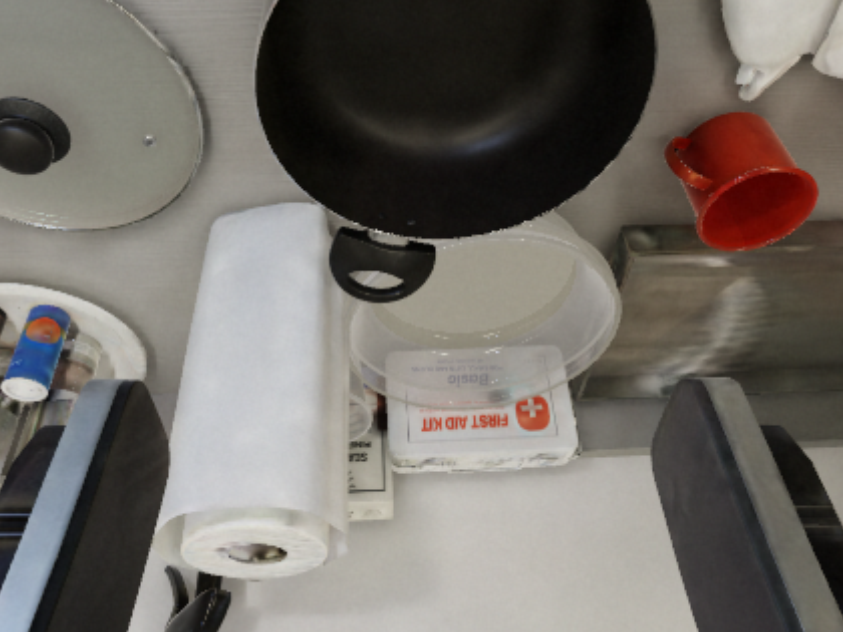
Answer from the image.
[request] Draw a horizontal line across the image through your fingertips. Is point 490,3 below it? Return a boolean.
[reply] false
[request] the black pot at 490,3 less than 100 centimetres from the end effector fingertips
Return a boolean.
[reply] true
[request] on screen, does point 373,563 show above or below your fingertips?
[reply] below
